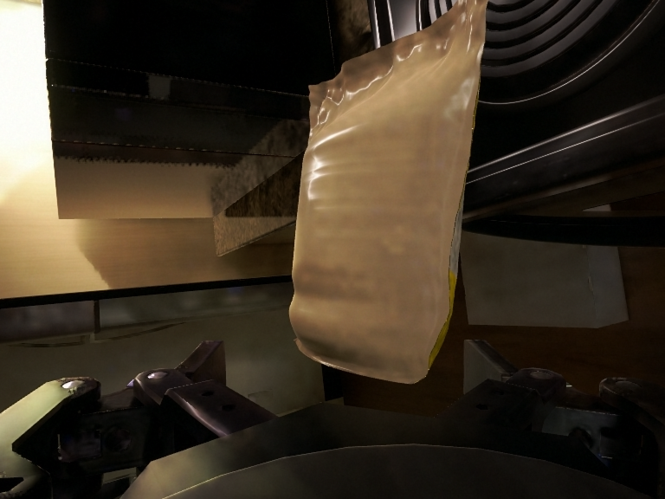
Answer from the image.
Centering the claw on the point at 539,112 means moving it 13.5 cm to the right and 12.6 cm up.
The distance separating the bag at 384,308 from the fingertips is 14.3 cm.
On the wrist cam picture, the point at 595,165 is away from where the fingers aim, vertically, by 8.5 cm up.
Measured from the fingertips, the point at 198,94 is 41.7 cm away.
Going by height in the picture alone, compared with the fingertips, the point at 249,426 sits lower.
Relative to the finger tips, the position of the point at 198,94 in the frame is higher.
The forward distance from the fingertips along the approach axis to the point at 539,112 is 13.4 cm.
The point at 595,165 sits 26.2 cm from the camera.
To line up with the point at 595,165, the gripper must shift right.
